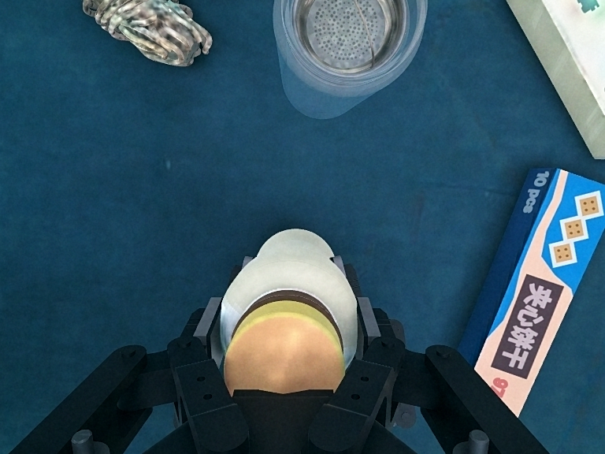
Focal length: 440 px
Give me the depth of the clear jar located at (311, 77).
Approximately 19.5 centimeters

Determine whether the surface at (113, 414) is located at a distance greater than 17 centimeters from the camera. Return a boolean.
False

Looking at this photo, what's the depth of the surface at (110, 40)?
Approximately 35.3 centimeters

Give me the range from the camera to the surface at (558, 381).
Approximately 41.6 centimeters

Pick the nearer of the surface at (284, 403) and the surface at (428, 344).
The surface at (284, 403)

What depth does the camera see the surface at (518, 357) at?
Approximately 36.6 centimeters

